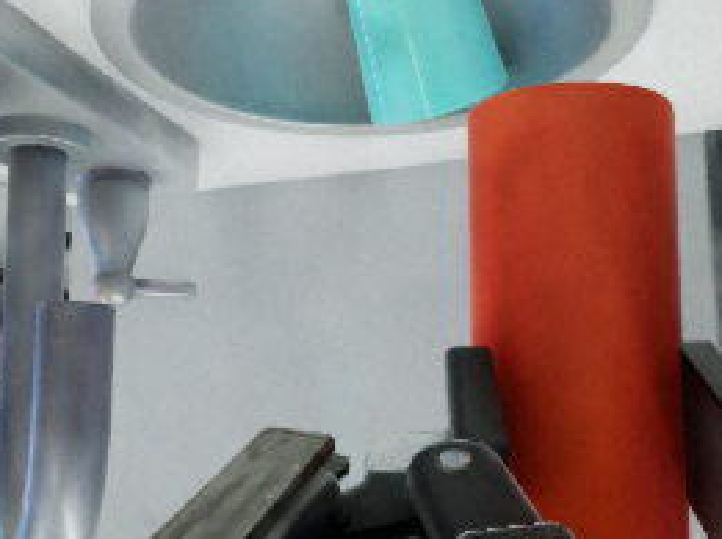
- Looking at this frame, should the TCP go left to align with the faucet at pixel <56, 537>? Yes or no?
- Yes
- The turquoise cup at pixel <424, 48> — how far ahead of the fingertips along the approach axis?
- 17.4 cm
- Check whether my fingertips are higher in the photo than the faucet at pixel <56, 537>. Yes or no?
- Yes
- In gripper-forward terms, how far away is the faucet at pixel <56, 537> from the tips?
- 5.5 cm
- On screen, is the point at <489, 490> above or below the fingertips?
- Below
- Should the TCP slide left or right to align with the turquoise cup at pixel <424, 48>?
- Left
